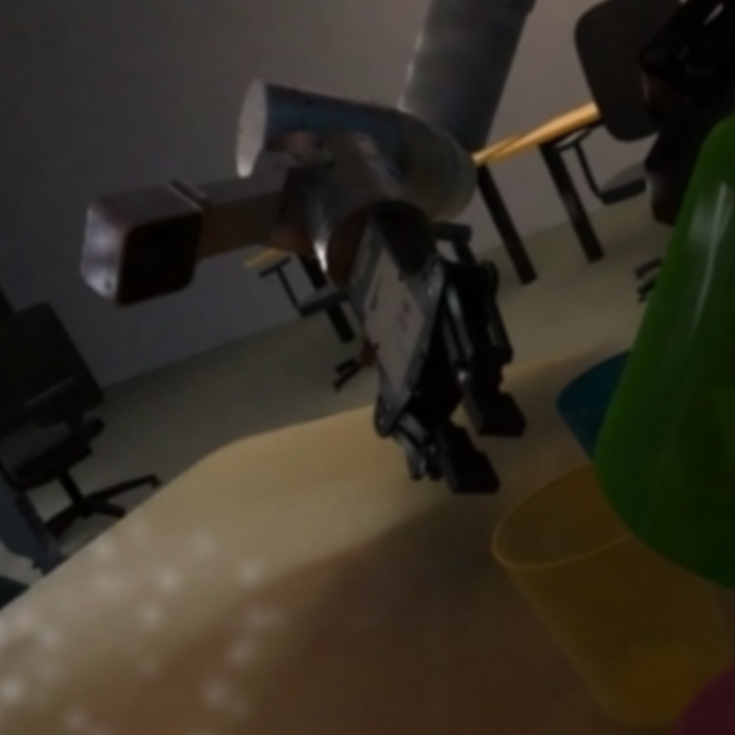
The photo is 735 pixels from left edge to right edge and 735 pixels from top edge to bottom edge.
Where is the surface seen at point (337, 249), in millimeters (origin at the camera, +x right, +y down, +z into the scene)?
(-13, -57, 468)

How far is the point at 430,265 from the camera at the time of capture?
39.4 cm

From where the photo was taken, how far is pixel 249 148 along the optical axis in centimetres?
54.8

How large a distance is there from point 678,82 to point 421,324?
205 millimetres

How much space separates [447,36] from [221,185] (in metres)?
0.423

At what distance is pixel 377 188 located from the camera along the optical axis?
1.536 feet

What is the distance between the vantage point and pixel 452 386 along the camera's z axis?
406 mm

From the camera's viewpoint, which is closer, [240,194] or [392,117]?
[240,194]

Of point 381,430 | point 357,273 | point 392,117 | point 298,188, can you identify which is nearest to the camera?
point 381,430

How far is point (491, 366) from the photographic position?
1.210 feet

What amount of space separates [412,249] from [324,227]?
0.053 m

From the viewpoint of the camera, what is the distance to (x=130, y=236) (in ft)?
1.312

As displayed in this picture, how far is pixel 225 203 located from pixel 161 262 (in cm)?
4.3

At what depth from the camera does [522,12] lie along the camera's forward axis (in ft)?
2.659

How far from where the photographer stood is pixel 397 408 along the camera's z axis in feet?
1.362

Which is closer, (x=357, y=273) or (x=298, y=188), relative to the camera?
(x=357, y=273)

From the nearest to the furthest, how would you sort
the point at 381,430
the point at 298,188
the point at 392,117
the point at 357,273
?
the point at 381,430
the point at 357,273
the point at 298,188
the point at 392,117

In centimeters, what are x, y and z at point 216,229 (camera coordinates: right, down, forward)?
(-6.7, -6.3, 45.1)

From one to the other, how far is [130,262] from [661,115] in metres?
0.251

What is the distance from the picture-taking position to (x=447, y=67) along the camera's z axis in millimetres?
812

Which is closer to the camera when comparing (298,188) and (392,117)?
(298,188)

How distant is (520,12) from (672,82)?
65.4 cm

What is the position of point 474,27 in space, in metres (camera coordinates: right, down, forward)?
(0.088, -0.283, 0.800)
